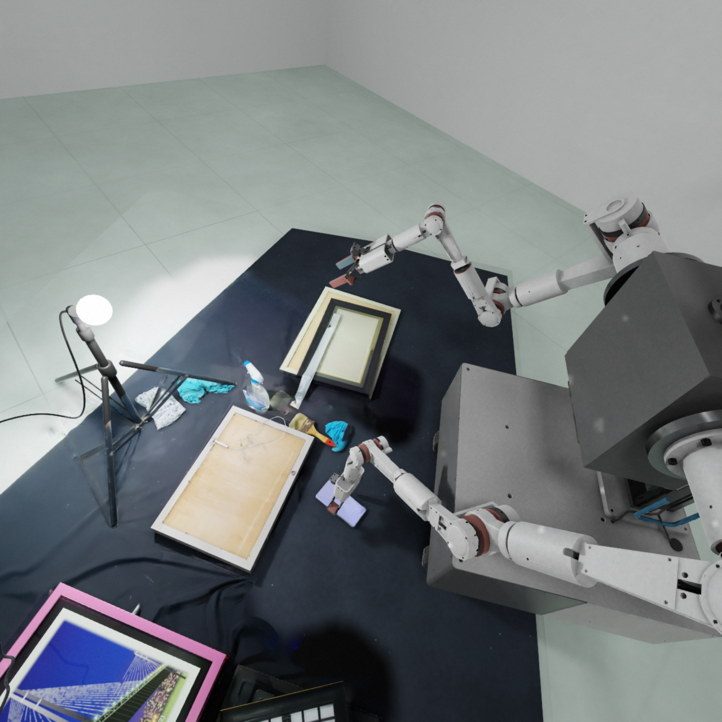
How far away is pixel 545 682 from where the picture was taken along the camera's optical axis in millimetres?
1041

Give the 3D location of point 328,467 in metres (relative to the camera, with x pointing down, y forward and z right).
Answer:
(0.351, 1.322, -0.109)

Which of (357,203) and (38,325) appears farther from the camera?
(357,203)

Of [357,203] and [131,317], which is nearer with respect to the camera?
[131,317]

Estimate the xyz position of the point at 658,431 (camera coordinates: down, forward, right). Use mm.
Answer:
(96, 548, 407)

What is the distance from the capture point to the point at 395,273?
2003mm

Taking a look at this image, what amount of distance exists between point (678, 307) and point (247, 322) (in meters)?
1.43

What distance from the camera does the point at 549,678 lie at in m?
1.05

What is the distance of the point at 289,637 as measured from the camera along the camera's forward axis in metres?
1.02

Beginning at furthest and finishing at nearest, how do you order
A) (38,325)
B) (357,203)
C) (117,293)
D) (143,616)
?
1. (357,203)
2. (117,293)
3. (38,325)
4. (143,616)

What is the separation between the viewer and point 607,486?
96.0 centimetres

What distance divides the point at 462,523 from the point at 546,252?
6.755 ft

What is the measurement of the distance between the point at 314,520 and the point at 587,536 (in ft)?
2.72

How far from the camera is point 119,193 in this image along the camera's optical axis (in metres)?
2.10

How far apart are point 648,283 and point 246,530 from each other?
1.11m

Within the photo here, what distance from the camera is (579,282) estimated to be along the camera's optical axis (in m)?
1.01

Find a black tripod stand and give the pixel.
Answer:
(100, 311)

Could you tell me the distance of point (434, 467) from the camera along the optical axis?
1375 mm
